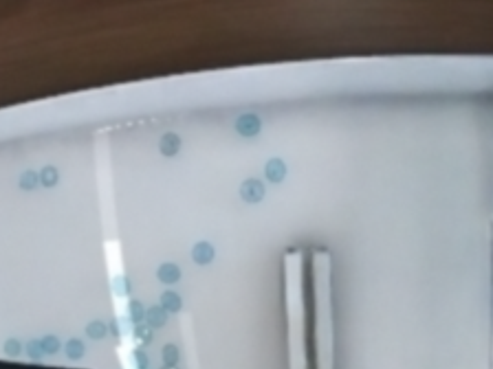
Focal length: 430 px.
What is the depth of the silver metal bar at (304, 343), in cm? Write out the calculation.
Actual size: about 1.9 cm
Edges: (288, 343), (331, 343)
Size in the image = 331 - 288 = 43 px
Distance from the camera = focal length * actual size / size in the image = 430 * 1.9 / 43 = 19.0 cm
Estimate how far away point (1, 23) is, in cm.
18.6
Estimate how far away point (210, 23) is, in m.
0.19
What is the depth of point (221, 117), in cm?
19.6
